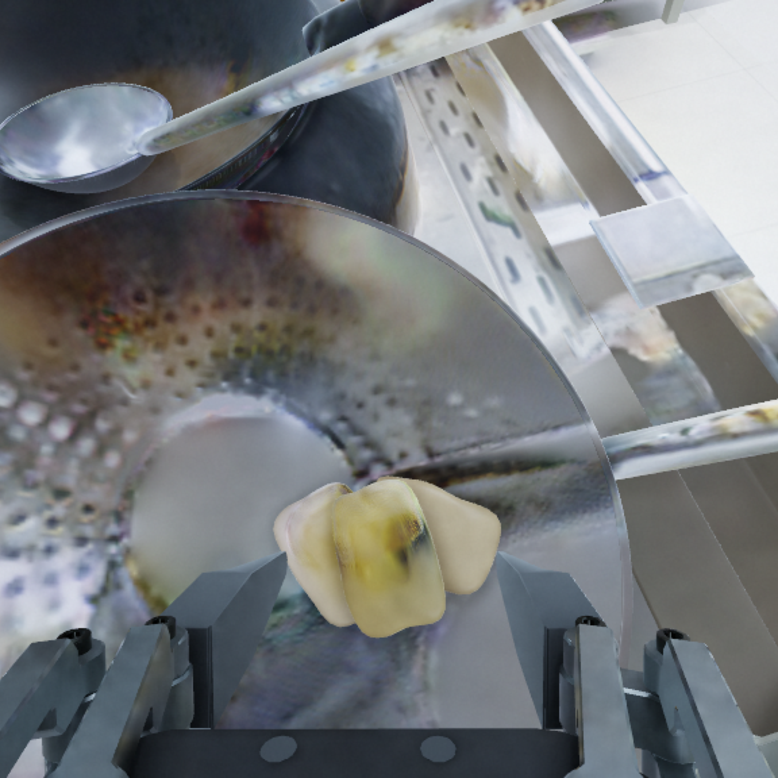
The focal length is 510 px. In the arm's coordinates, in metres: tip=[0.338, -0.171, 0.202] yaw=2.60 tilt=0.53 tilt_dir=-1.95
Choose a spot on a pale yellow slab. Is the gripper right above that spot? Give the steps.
Pale yellow slab: at (396, 549)
Where the gripper would land: (420, 594)
Gap right in the image ≈ -0.012 m
Gap up in the image ≈ 0.022 m
Image right, in the arm's axes = (cos(yaw), sin(yaw)) = (cos(2.60), sin(2.60)) = (-0.857, 0.516)
Image up, in the arm's axes = (-sin(yaw), cos(yaw)) = (-0.516, -0.857)
Move = gap right × image right + gap up × image up = -0.012 × (-0.857, 0.516) + 0.022 × (-0.516, -0.857) = (-0.001, -0.025) m
Target = tip + move = (0.338, -0.171) + (-0.001, -0.025) = (0.337, -0.196) m
Distance to move = √((-0.001)² + (-0.025)²) = 0.025 m
Lined up (within 0.02 m)? 0.025 ≥ 0.02, so no
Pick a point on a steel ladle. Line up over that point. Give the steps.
Steel ladle: at (85, 135)
Where the gripper would land: (420, 594)
Gap right in the image ≈ -0.249 m
Gap up in the image ≈ 0.321 m
Image right, in the arm's axes = (cos(yaw), sin(yaw)) = (cos(2.60), sin(2.60)) = (-0.857, 0.516)
Image up, in the arm's axes = (-sin(yaw), cos(yaw)) = (-0.516, -0.857)
Move = gap right × image right + gap up × image up = -0.249 × (-0.857, 0.516) + 0.321 × (-0.516, -0.857) = (0.048, -0.404) m
Target = tip + move = (0.338, -0.171) + (0.048, -0.404) = (0.386, -0.575) m
Distance to move = √(0.048² + (-0.404)²) = 0.407 m
Lined up before moving (within 0.02 m)? 0.407 ≥ 0.02, so no
